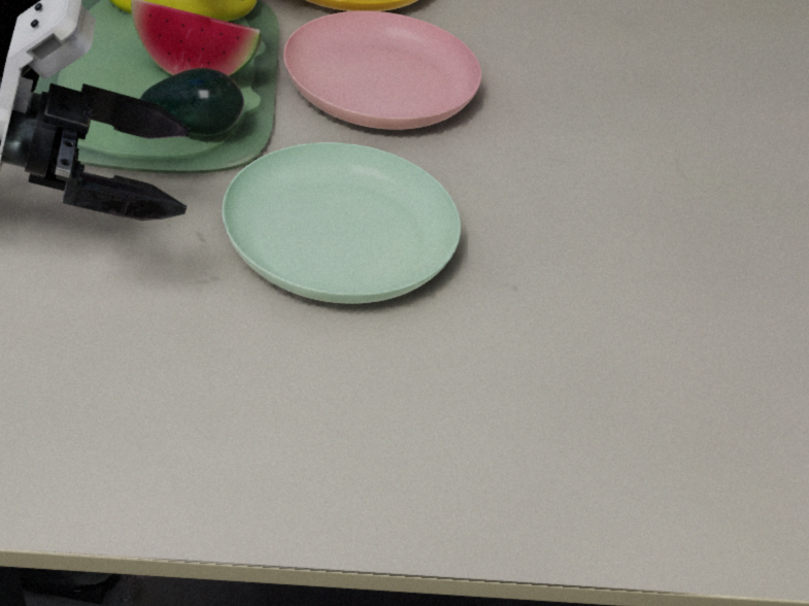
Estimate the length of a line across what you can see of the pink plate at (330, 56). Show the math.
Real span ≈ 19.2 cm
Edges: (283, 56), (480, 84)
Apparent span = √((480 − 283)² + (84 − 56)²) = 199 px
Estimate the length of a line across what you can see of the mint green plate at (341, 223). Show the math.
Real span ≈ 19.3 cm
Edges: (222, 206), (459, 239)
Apparent span = √((459 − 222)² + (239 − 206)²) = 239 px
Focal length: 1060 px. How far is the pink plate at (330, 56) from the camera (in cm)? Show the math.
Depth = focal length × real span / apparent span = 1060 × 19.2 / 199 = 102.3 cm
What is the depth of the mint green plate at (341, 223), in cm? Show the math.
Depth = focal length × real span / apparent span = 1060 × 19.3 / 239 = 85.6 cm
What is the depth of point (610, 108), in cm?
106.3
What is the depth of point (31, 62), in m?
0.661
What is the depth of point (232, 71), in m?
0.968
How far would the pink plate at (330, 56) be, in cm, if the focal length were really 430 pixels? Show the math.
Depth = focal length × real span / apparent span = 430 × 19.2 / 199 = 41.5 cm
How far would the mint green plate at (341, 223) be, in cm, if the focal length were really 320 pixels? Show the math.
Depth = focal length × real span / apparent span = 320 × 19.3 / 239 = 25.8 cm
